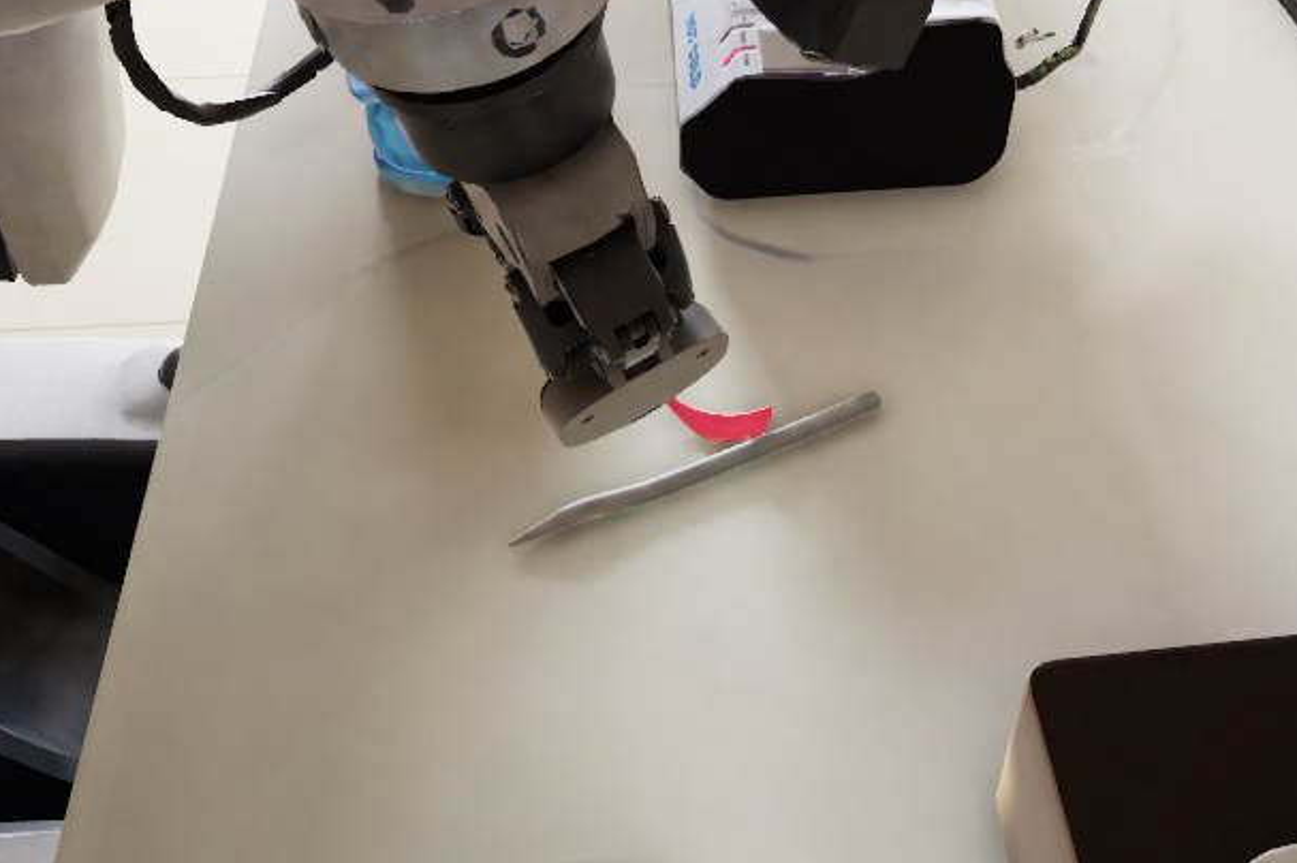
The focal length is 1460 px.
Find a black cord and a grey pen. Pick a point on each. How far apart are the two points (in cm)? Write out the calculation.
Black cord: at (1090, 7), depth ≈ 64.8 cm
Grey pen: at (642, 490), depth ≈ 52.6 cm
Difference across the image ≈ 28.4 cm
Depth difference = 64.8 − 52.6 = 12.2 cm
Straight-line distance = √(difference across the image² + depth difference²) = √(28.4² + 12.2²) = 30.9 cm
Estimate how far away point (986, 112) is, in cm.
60.0
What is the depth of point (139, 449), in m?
1.093
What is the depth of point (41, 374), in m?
1.147
